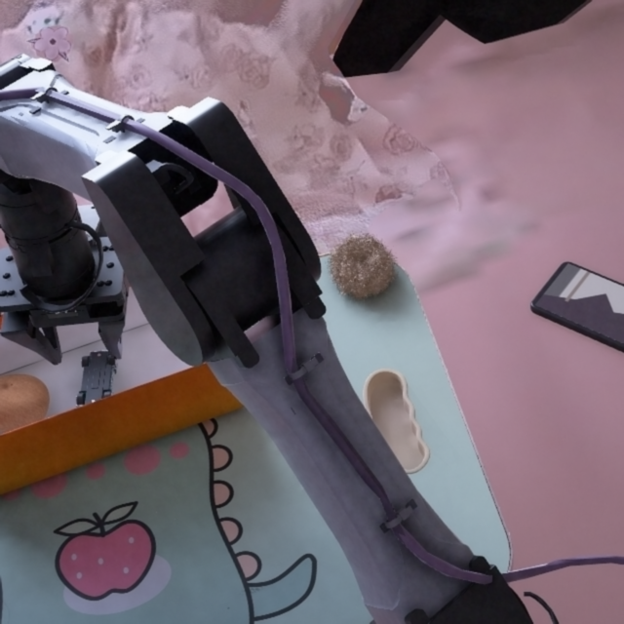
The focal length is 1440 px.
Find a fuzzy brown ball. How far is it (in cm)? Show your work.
Position in the image: (370, 274)
Edges: (337, 282), (387, 248)
Apparent span = sqrt((387 - 337)^2 + (282 - 248)^2) = 60 px
Actual span: about 5.4 cm
Depth = focal length * actual span / apparent span = 1440 * 5.4 / 60 = 129.6 cm
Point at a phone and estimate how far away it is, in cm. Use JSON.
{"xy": [568, 303], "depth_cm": 141.8}
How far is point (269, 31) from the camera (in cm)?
170.7
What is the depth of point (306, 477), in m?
0.846
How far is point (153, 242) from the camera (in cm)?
78.8
